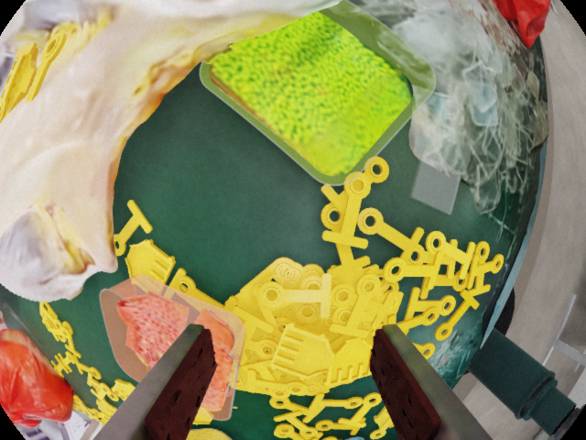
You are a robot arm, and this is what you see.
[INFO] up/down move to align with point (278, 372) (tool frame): down 4 inches
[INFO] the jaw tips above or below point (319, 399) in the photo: above
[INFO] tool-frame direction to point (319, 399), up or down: down
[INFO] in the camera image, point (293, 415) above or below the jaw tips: below
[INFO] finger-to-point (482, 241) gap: 8 inches
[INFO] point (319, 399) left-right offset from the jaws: right 1 inch
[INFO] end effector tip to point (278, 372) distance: 6 inches
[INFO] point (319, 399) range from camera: 7 inches
